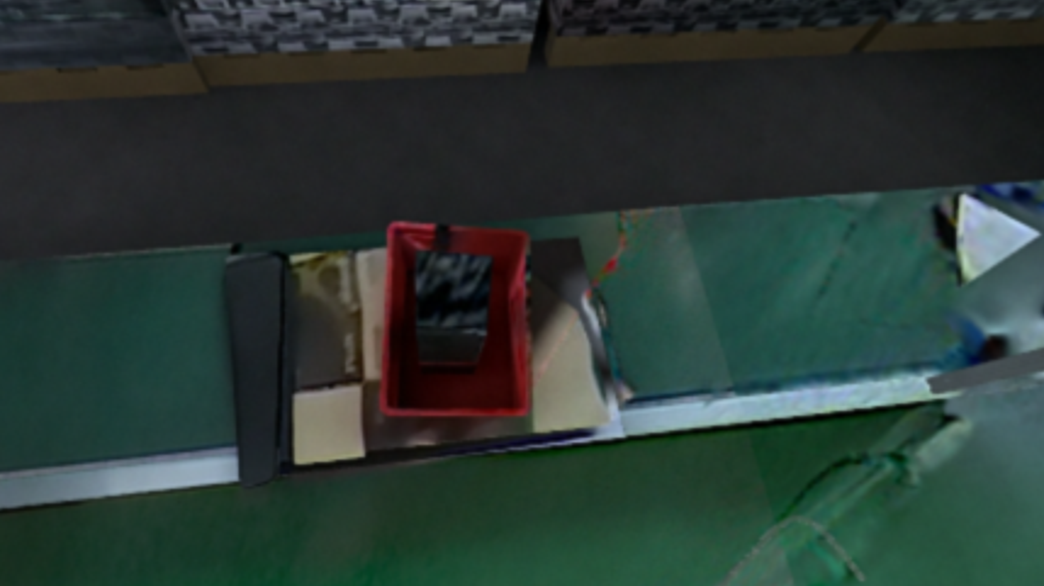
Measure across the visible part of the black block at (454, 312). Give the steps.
Physical size ≈ 8.4 cm
Opposite edges: (416, 312), (488, 312)
Apparent size = 488 − 416 = 72 px
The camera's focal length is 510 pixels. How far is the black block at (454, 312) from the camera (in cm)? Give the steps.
Depth = focal length × physical size ÷ apparent size = 510 × 8.4 ÷ 72 = 59.5 cm
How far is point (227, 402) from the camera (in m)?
0.772
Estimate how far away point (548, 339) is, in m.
0.827
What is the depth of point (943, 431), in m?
0.821
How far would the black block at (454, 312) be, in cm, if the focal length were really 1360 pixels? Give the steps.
Depth = focal length × physical size ÷ apparent size = 1360 × 8.4 ÷ 72 = 158.7 cm
